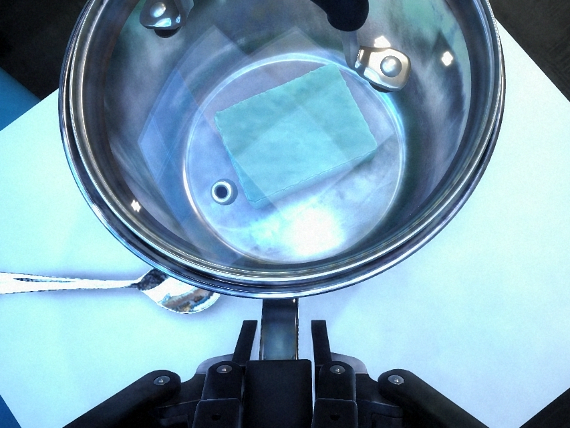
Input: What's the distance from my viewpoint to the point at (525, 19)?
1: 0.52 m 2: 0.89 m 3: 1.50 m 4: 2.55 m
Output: 2
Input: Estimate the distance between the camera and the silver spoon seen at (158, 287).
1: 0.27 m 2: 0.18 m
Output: 1
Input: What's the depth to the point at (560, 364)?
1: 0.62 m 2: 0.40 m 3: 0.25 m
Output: 3
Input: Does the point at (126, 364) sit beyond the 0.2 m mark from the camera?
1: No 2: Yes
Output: 2
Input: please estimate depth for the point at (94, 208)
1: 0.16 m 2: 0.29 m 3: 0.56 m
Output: 1
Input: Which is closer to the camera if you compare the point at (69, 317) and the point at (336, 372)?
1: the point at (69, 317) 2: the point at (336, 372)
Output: 2
